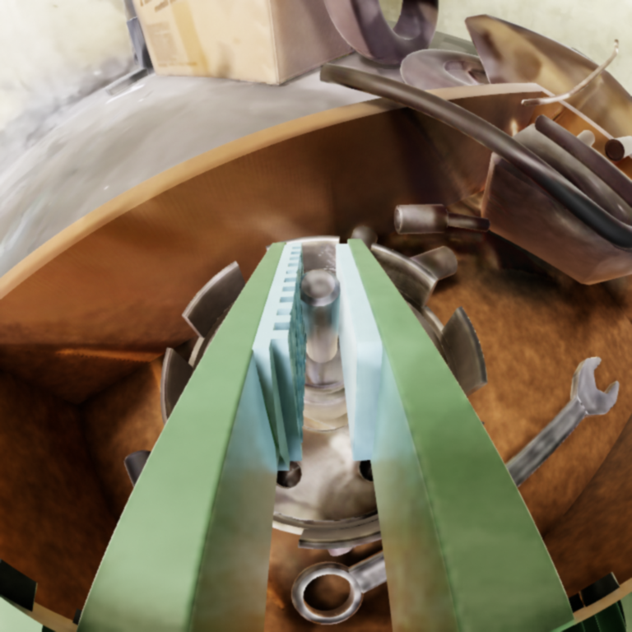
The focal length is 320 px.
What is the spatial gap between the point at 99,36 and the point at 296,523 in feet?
2.928

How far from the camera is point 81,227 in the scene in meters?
0.099

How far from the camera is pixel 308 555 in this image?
0.137 m

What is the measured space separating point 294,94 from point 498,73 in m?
0.275

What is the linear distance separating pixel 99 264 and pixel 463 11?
1.087 metres

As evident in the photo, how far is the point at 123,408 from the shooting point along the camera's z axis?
17.5 centimetres

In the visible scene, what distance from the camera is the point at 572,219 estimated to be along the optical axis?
0.410 feet

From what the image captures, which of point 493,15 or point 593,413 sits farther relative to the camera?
point 493,15

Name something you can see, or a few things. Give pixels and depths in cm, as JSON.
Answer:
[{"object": "silver open end wrench", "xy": [581, 397], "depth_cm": 15.9}]

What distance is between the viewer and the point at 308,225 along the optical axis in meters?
0.172

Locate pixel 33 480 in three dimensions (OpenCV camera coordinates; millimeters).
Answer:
(-131, 76, 95)

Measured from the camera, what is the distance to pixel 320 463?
11.6 centimetres

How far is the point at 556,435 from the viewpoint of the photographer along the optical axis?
15.0cm

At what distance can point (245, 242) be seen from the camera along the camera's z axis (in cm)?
15.5

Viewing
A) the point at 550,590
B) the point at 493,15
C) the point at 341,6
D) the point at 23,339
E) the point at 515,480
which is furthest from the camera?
the point at 493,15

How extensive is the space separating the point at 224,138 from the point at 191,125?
0.077 metres

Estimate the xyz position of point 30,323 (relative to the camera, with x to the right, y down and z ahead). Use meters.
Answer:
(-0.128, 0.003, 0.105)

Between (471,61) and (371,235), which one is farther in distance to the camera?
(471,61)
